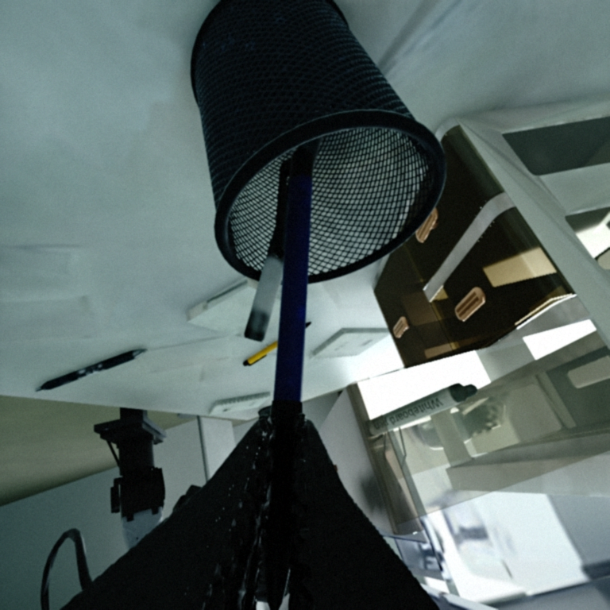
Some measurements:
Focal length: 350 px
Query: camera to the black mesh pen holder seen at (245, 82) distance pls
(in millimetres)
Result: 116 mm
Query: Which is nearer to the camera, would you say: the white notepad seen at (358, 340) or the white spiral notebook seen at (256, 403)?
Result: The white notepad
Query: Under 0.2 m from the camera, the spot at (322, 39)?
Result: Yes
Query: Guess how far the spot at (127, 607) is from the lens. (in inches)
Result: 1.5 in
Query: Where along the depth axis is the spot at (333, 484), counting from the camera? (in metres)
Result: 0.063 m
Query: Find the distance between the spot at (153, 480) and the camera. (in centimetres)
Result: 64.9 cm
